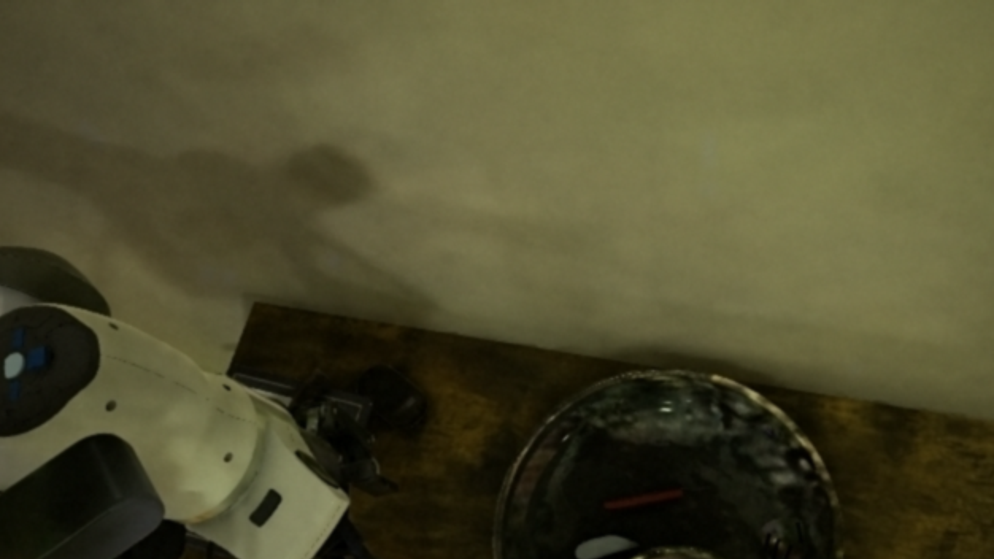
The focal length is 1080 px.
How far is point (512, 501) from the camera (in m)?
0.887
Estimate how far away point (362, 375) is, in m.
0.976
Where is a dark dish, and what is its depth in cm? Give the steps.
Position in the image: (634, 448)
Endpoints: (494, 527), (843, 527)
Span in the image = 843 - 494 = 349 px
Real span ≈ 27.8 cm
Depth = focal length × real span / span in the image = 1080 × 27.8 / 349 = 86.0 cm
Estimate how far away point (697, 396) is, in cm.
91.7
